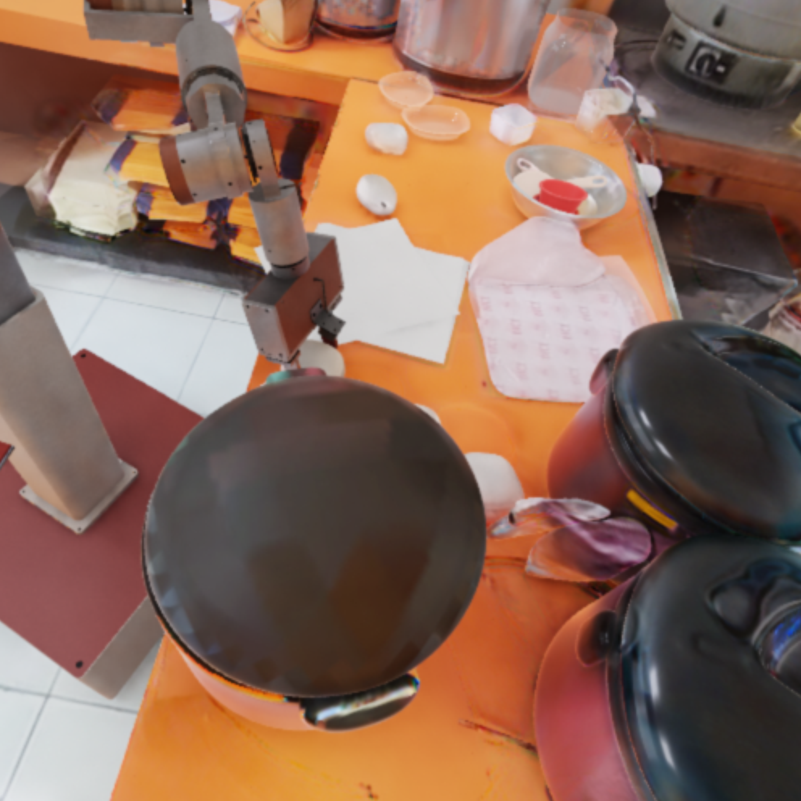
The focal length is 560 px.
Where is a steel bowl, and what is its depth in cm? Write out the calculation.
Pixel: (611, 196)
Endpoints: (505, 172), (624, 201)
Size in pixels = sqrt((624 - 505)^2 + (201 - 172)^2) = 122 px
True size ≈ 23.0 cm
Distance from the camera = focal length * true size / size in pixels = 560 * 23.0 / 122 = 105.6 cm
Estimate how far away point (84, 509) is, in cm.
118.5
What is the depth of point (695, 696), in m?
0.380
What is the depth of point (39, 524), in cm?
119.4
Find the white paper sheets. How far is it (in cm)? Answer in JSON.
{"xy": [417, 297], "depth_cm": 92.9}
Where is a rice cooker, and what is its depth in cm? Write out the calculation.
Pixel: (360, 496)
Endpoints: (218, 700), (400, 397)
Size in pixels = sqrt((400 - 218)^2 + (700 - 397)^2) = 353 px
True size ≈ 27.8 cm
Distance from the camera = focal length * true size / size in pixels = 560 * 27.8 / 353 = 44.1 cm
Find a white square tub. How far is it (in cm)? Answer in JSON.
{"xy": [506, 118], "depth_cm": 130.3}
